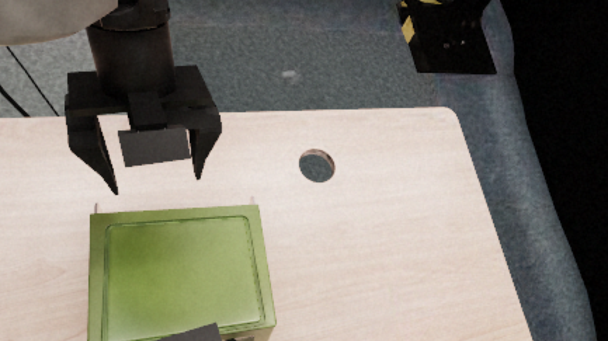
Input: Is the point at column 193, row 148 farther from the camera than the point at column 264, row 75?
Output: no
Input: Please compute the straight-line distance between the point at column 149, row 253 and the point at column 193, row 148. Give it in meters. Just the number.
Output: 0.115
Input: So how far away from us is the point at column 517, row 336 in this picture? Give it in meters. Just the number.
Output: 0.577
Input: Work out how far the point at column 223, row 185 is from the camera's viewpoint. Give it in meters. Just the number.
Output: 0.585
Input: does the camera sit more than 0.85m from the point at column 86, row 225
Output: no
